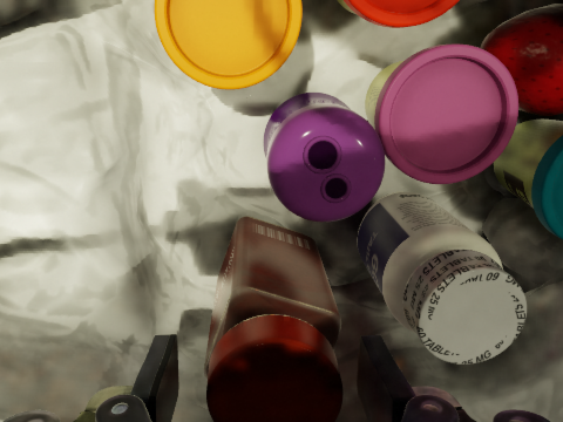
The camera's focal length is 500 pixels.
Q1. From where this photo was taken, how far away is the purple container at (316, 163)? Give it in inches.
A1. Approx. 7.1 in

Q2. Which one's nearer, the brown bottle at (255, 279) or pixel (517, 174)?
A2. The brown bottle at (255, 279)

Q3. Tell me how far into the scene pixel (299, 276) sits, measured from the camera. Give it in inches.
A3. Approx. 7.8 in

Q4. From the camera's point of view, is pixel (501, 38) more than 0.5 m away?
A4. No

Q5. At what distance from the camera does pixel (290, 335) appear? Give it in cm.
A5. Approx. 15.2 cm

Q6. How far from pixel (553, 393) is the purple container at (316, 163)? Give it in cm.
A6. Approx. 11.3 cm

